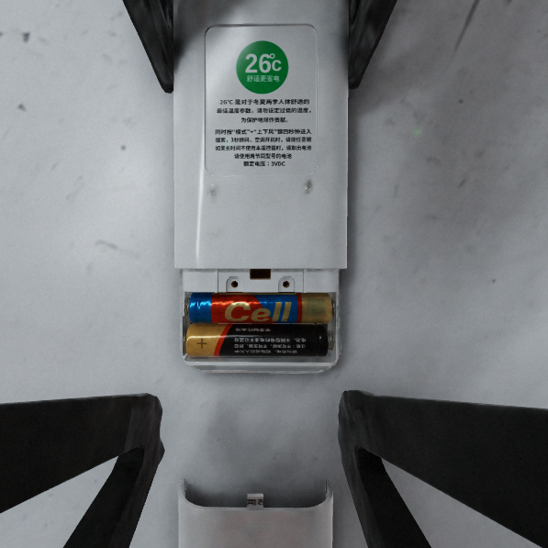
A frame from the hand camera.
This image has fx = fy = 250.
How does the arm need to move the fingertips, in the gripper frame, to reach pixel (x=495, y=106)?
Options: right by 8.7 cm, down by 10.1 cm, forward by 1.3 cm | left by 8.7 cm, down by 10.1 cm, forward by 1.3 cm | left by 8.7 cm, up by 10.1 cm, forward by 1.3 cm | right by 8.7 cm, up by 10.1 cm, forward by 1.3 cm
right by 8.7 cm, up by 10.1 cm, forward by 1.3 cm
how far ahead along the gripper direction is pixel (x=24, y=168)
Options: 3.4 cm | 6.8 cm | 1.6 cm
1.6 cm
Along the approach vector, what's the offset from the TCP to pixel (x=531, y=173)?
1.5 cm
Give the two-axis move, ignoring depth, that centers the gripper on pixel (x=24, y=168).
Options: right by 8.3 cm, down by 8.0 cm | left by 8.3 cm, down by 8.0 cm | left by 8.3 cm, up by 8.0 cm | right by 8.3 cm, up by 8.0 cm
left by 8.3 cm, up by 8.0 cm
Up or down in the image to point at pixel (x=531, y=173)?
Options: down | up
up
